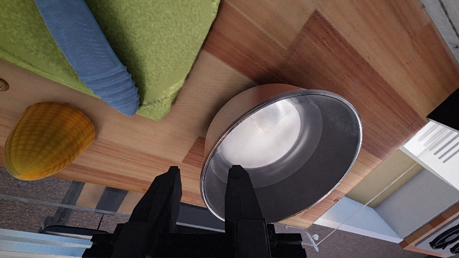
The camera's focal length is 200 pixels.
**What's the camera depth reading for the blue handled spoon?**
9.9 cm

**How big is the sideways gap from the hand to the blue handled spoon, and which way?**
left by 4.6 cm

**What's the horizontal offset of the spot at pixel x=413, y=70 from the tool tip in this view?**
right by 17.7 cm

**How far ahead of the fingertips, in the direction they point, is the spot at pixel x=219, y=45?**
5.1 cm

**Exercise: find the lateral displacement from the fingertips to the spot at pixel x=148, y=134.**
left by 4.5 cm

